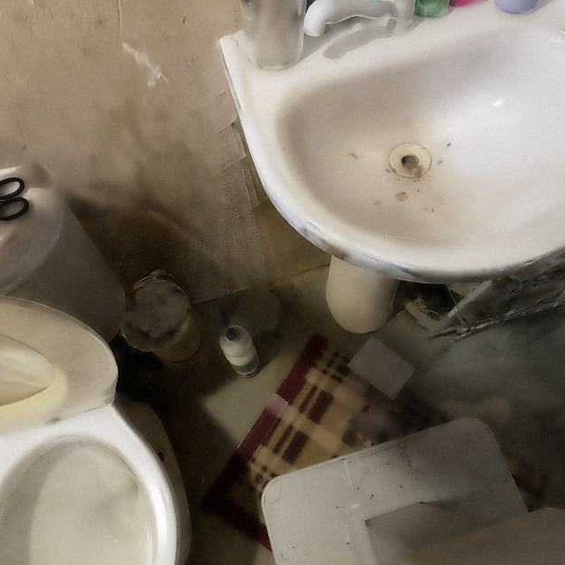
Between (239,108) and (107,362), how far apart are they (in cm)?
42.4

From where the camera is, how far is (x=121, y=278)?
1.106 m

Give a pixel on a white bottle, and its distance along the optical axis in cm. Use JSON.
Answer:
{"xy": [246, 362], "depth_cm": 115.3}

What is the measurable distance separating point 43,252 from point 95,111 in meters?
0.217

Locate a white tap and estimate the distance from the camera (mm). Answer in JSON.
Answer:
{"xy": [399, 19], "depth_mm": 567}

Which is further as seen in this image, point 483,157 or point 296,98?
point 483,157

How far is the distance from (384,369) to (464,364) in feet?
0.720

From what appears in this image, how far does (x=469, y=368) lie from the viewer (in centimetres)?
125.4

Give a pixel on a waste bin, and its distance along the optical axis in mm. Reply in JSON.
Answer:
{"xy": [171, 328], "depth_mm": 1071}

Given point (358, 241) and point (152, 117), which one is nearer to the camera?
point (358, 241)

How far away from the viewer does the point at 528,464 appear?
1.155m

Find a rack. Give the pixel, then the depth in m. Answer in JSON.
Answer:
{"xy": [476, 324], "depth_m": 1.164}

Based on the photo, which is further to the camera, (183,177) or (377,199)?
(183,177)

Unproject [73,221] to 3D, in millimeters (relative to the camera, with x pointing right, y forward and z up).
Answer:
(-314, 686, 92)

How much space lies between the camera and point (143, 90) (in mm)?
642

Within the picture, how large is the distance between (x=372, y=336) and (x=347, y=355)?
0.092 meters

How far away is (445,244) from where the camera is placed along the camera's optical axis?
0.471m

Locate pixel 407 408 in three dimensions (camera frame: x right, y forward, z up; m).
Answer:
(0.332, 1.216, -0.335)

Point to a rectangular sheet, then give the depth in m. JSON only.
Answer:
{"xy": [375, 363], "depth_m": 1.266}

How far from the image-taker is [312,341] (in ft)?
4.256

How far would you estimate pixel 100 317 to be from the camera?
80.7cm

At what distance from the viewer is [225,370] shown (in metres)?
1.280
